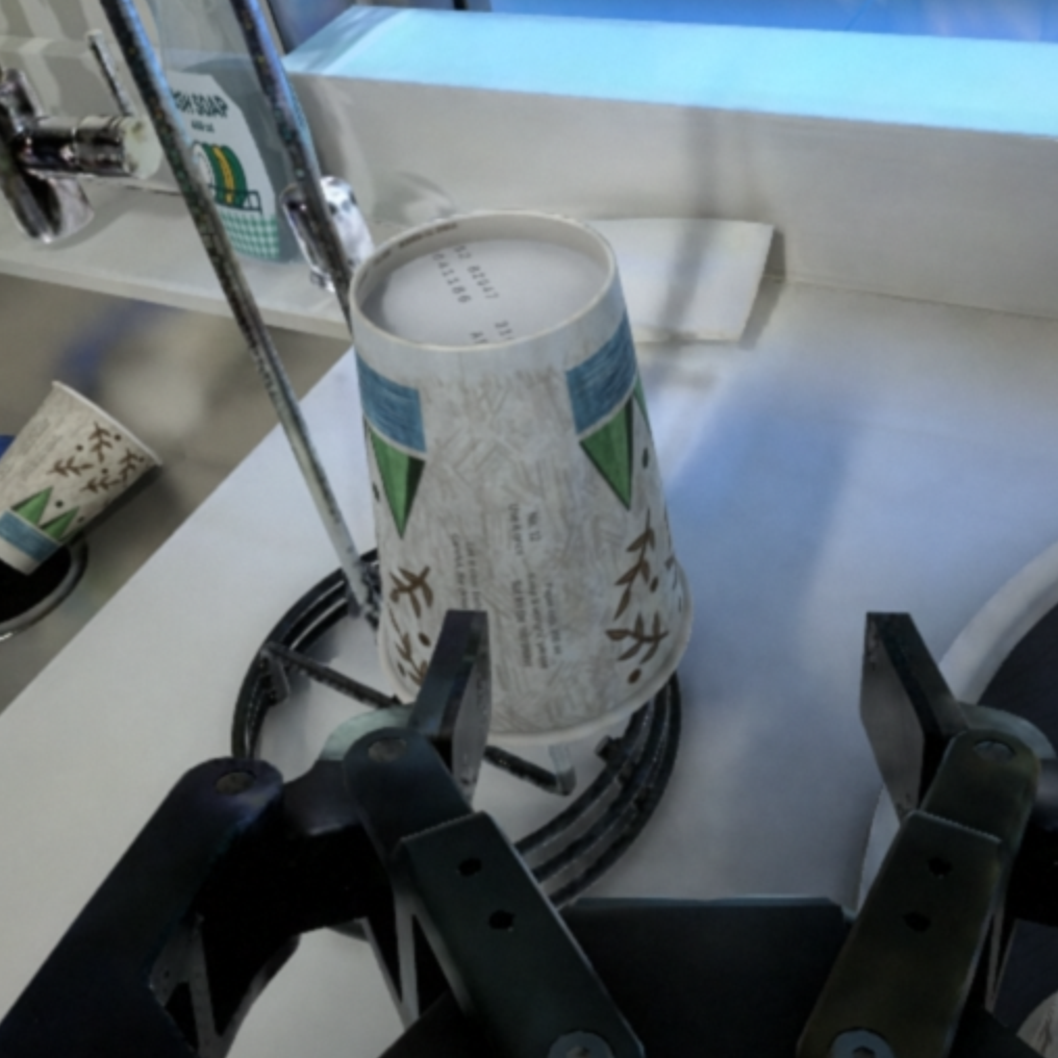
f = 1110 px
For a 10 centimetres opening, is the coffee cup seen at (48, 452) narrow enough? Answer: yep
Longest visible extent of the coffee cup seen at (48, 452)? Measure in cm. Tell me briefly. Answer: Probably 11.5 centimetres.
